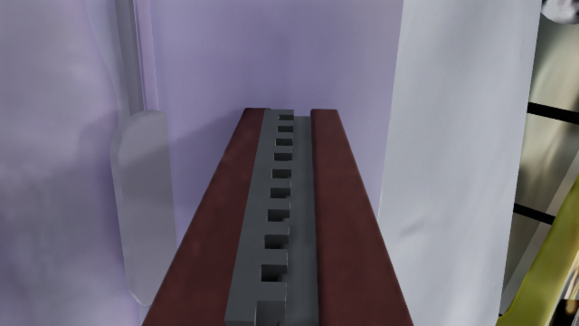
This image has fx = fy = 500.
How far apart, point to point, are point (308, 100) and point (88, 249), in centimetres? About 4.0 cm.
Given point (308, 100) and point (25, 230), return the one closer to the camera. Point (25, 230) is in front.
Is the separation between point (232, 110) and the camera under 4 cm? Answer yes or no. no
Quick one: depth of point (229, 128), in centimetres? Looks like 7.0 cm.
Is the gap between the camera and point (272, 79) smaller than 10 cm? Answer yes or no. yes
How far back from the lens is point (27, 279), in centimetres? About 6.3 cm from the camera.
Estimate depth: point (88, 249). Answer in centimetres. It's 6.7 cm away.
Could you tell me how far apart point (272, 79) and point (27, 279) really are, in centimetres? Around 4.2 cm.
